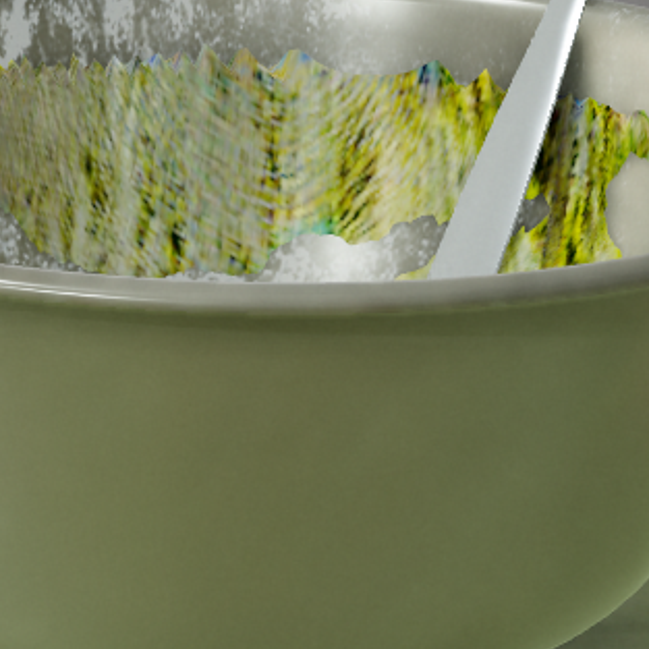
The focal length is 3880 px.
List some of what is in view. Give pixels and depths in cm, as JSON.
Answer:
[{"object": "metal filling spatula", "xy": [546, 61], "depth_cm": 104.1}, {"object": "minced vegetable filling", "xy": [71, 154], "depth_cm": 106.1}]

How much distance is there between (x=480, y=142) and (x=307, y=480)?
0.257 metres

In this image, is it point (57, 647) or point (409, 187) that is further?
point (409, 187)

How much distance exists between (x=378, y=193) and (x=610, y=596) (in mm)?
205

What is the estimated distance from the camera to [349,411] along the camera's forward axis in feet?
2.651

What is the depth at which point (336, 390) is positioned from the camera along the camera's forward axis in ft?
2.639

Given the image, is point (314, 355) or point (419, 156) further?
point (419, 156)

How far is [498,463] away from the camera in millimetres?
829

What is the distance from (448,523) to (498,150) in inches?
8.76

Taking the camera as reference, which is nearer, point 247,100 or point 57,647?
point 57,647

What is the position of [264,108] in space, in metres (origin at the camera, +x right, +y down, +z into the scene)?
(-0.017, -0.059, 1.070)

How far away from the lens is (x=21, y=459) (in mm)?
822

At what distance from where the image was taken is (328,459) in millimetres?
814

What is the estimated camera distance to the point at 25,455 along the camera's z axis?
0.821m

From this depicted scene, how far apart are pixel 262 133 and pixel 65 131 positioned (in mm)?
54

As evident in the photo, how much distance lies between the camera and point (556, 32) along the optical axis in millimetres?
1043

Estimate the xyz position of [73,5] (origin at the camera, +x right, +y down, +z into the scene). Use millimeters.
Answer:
(-68, -87, 1063)

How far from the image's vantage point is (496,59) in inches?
41.58
